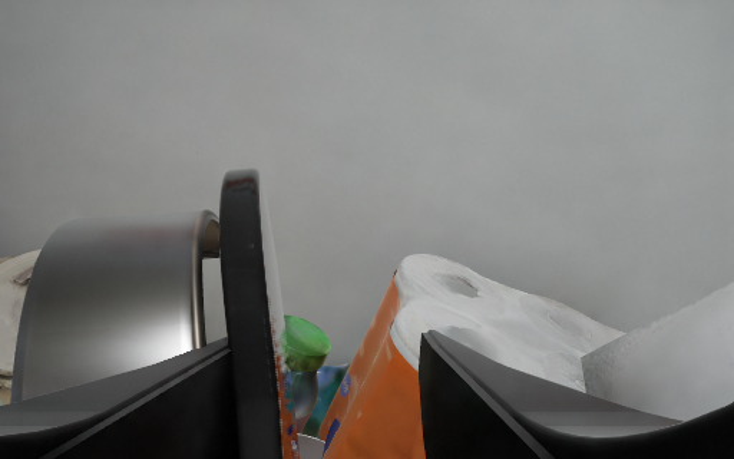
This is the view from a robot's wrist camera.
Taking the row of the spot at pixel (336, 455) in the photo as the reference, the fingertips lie above it.
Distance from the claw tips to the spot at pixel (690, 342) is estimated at 7.0 cm.
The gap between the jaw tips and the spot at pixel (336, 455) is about 39.0 cm.
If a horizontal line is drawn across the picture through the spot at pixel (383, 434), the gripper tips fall above it.
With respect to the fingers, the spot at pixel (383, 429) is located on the right.
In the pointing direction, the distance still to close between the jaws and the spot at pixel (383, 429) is 17.5 cm.
